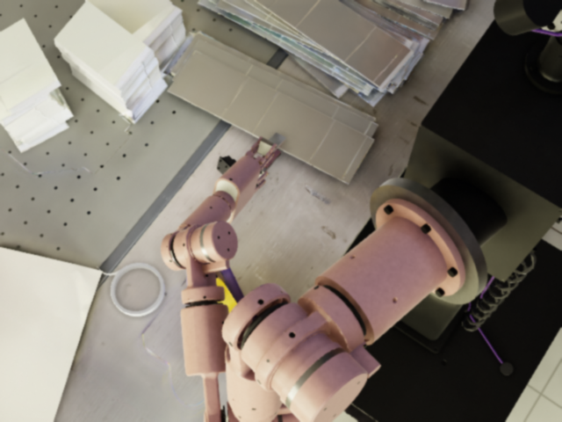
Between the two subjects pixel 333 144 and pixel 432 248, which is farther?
pixel 333 144

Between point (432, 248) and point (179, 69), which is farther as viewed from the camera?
point (179, 69)

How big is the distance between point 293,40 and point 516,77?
688 mm

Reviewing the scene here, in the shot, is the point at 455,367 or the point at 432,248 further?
the point at 455,367

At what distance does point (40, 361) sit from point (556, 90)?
35.60 inches

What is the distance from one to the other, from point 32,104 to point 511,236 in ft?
2.82

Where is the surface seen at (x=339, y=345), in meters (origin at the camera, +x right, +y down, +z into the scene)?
(0.061, 0.140, 0.875)

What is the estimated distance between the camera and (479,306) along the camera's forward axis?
1.68 metres

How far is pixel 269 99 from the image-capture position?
151.9 cm

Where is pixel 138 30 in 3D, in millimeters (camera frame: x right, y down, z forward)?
(-256, -323, 1510)

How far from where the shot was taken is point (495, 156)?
2.960 ft

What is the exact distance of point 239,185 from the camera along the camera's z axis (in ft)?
4.28

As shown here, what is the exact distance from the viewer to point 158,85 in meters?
1.54

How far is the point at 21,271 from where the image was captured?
1.42 m

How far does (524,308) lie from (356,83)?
2.341ft

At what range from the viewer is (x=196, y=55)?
5.096 ft

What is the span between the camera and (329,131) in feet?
4.90
